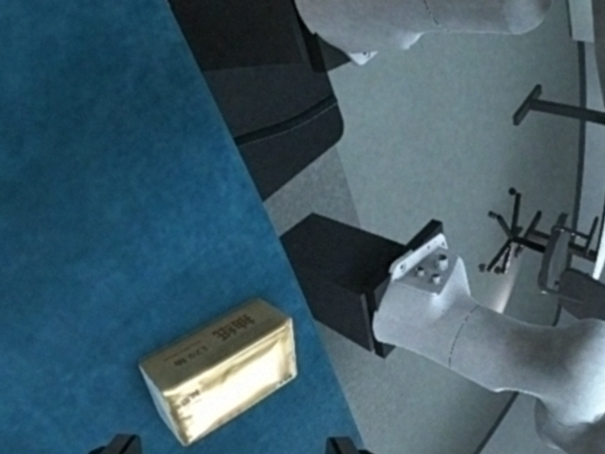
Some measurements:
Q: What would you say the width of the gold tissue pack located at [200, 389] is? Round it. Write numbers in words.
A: Four inches
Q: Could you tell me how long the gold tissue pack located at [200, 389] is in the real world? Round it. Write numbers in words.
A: Seven inches
